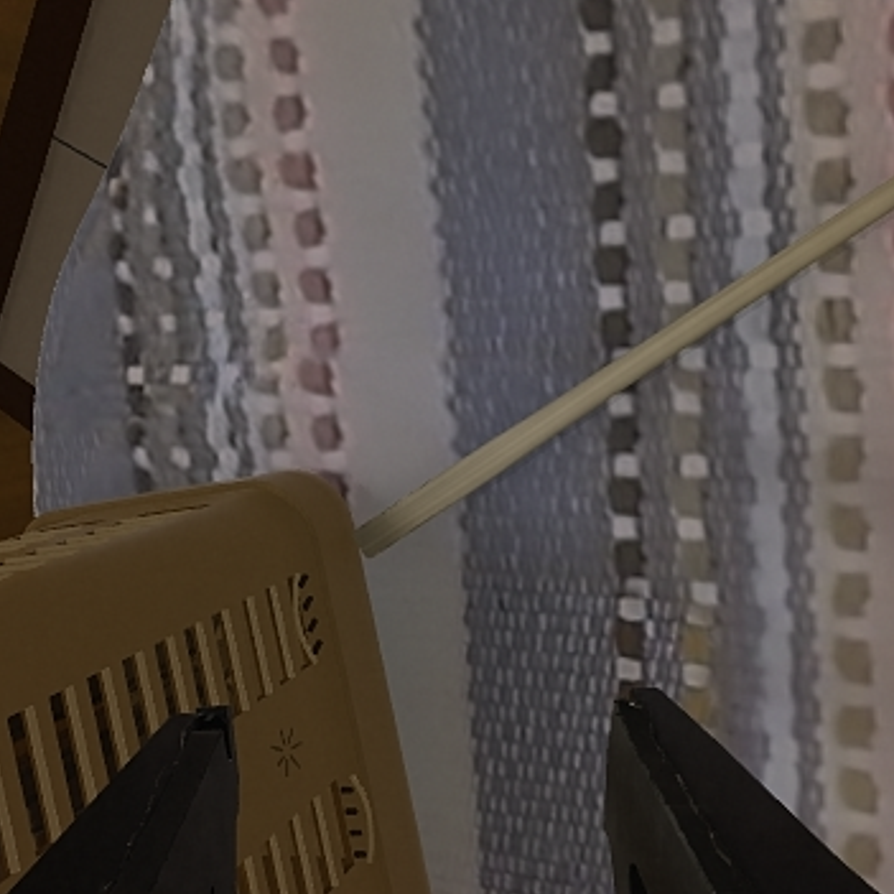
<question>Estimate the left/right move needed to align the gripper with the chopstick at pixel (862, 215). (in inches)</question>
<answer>Should be 3.4 in to the right.</answer>
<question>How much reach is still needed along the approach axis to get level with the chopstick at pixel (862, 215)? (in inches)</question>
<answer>About 4.7 in along the axis.</answer>
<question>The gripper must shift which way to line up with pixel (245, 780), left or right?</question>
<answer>Confirmed: left.</answer>
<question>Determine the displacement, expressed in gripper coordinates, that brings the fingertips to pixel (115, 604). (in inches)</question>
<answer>You'd move 2.0 in to the left, 1.9 in down and 3.2 in forward.</answer>
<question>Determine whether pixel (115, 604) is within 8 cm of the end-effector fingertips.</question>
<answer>no</answer>
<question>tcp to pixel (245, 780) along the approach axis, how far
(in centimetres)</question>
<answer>About 8.3 cm, forward only.</answer>
